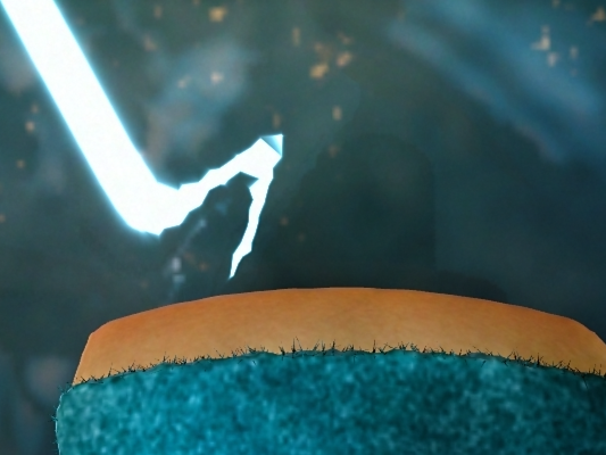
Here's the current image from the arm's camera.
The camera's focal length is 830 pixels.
Q1. how far is it pixel (66, 171) to pixel (562, 320)
Give it in inches.
A1. 2.8 inches

Q2. Which is the more faraway one, pixel (447, 99) or pixel (550, 332)?
A2. pixel (447, 99)

Q3. quick q: pixel (66, 171) under 9 inches from the cam? Return a boolean.
A3. true

Q4. I wonder if pixel (571, 237) is further away from the camera than pixel (459, 314). Return a boolean.
A4. true

Q5. Could you check which is nearer to the camera, pixel (562, 320) or pixel (209, 100)?
A5. pixel (562, 320)

